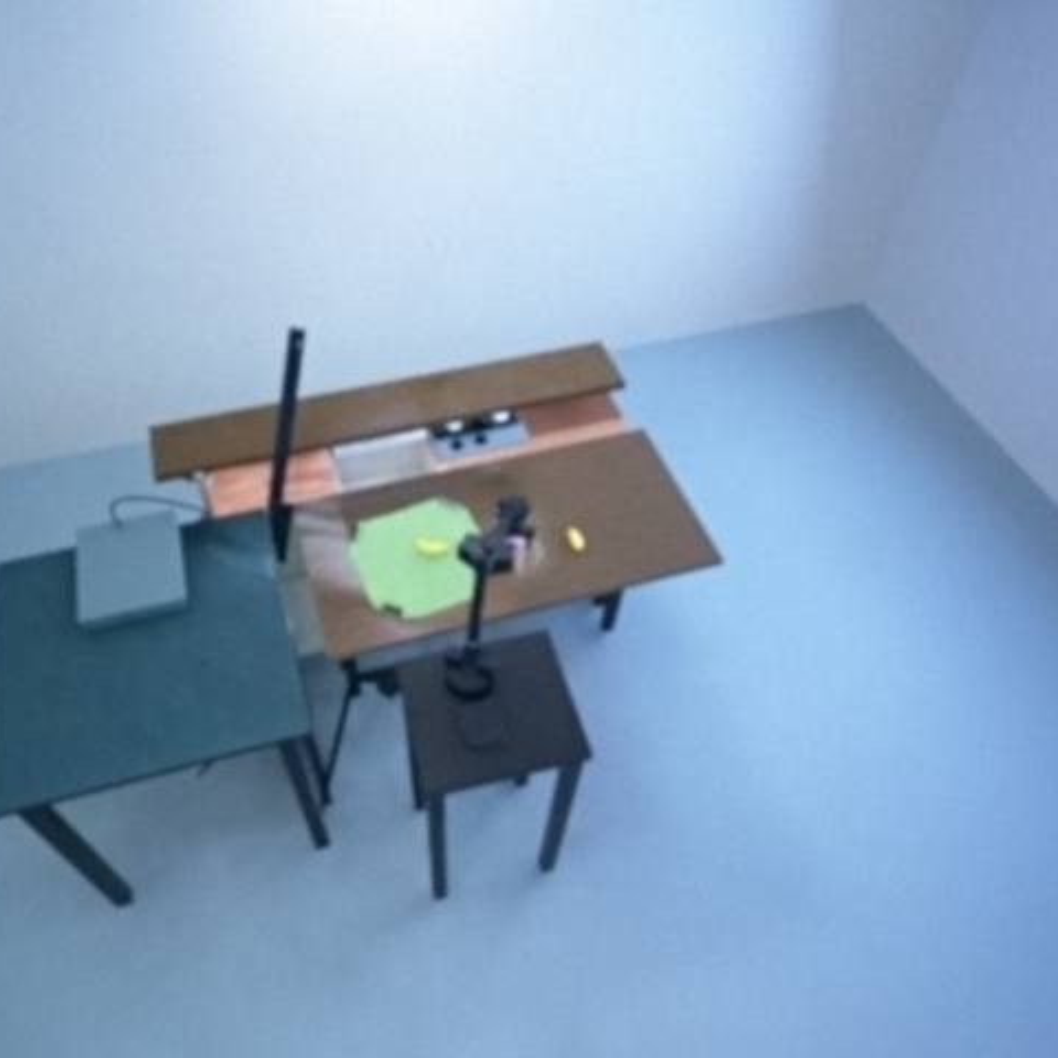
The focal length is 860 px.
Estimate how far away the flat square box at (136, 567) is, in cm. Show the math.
Actual span ≈ 22.4 cm
Edge pixels: (77, 580), (180, 558)
Apparent span = √((180 − 77)² + (580 − 558)²) = 105 px
Distance = focal length × actual span / apparent span = 860 × 22.4 / 105 = 183.5 cm
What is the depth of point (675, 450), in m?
3.244
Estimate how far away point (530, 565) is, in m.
1.982
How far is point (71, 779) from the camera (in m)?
1.648
